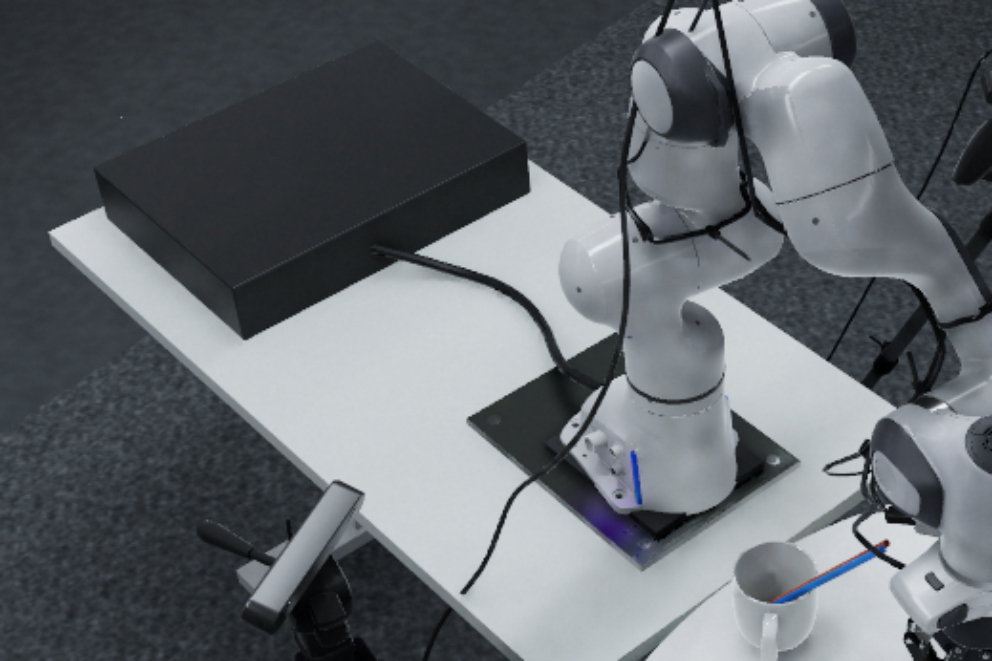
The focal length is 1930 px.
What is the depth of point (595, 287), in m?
1.967
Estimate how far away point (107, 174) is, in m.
2.596
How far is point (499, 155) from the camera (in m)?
2.622
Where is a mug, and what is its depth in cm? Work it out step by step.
Pixel: (765, 574)
Opposite edges: (733, 605), (817, 605)
Size in the image = 817 - 733 = 84 px
Actual size ≈ 8.9 cm
Depth = focal length × actual size / size in the image = 1930 × 8.9 / 84 = 204.5 cm
